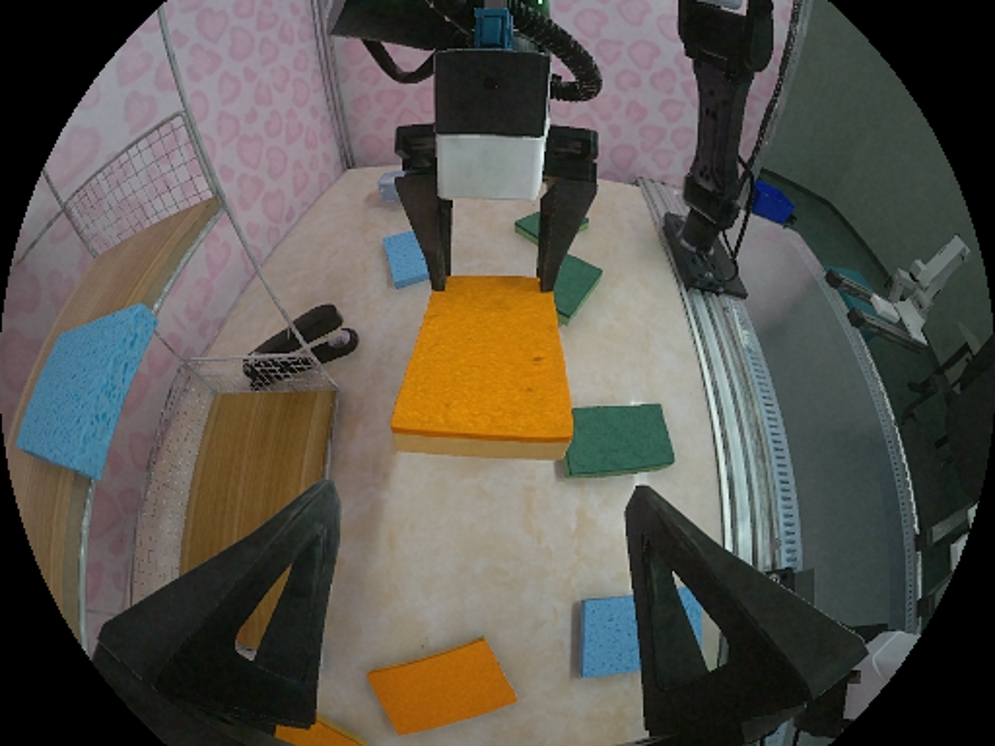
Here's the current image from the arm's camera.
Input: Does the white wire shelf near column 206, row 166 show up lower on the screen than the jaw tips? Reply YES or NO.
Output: NO
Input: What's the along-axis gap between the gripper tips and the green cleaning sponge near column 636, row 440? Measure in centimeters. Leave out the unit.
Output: 17.8
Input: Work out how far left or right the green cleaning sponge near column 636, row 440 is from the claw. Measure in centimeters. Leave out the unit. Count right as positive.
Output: 14.5
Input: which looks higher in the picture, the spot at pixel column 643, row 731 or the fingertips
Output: the fingertips
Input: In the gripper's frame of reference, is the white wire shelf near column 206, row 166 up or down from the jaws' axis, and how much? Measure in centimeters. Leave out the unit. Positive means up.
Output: 12.5
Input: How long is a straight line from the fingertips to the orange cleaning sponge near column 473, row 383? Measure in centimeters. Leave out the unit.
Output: 5.3
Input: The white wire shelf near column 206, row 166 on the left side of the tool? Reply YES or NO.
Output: YES
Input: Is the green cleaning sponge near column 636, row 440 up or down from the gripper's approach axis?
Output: down
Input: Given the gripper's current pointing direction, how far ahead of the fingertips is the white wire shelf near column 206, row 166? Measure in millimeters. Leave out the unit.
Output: 117
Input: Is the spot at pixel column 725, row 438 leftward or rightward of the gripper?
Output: right
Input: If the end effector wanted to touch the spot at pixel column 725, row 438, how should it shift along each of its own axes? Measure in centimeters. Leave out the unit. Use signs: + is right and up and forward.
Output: 28.1, -16.3, 19.1
